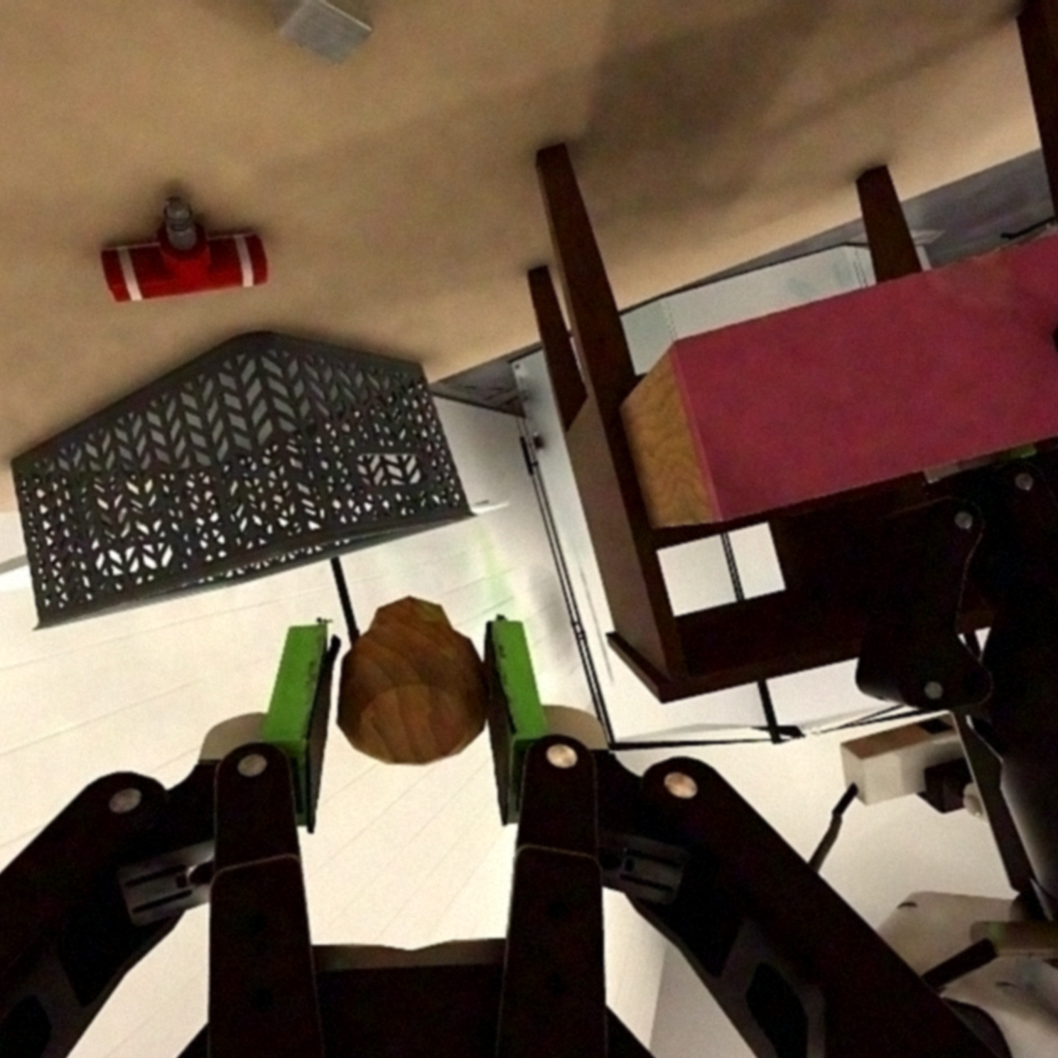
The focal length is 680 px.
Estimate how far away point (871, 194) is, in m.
0.391
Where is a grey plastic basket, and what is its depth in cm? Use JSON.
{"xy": [329, 385], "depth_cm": 43.2}
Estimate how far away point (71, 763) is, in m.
1.764
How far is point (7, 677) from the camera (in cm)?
167.5
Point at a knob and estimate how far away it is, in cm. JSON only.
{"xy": [388, 706], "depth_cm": 13.7}
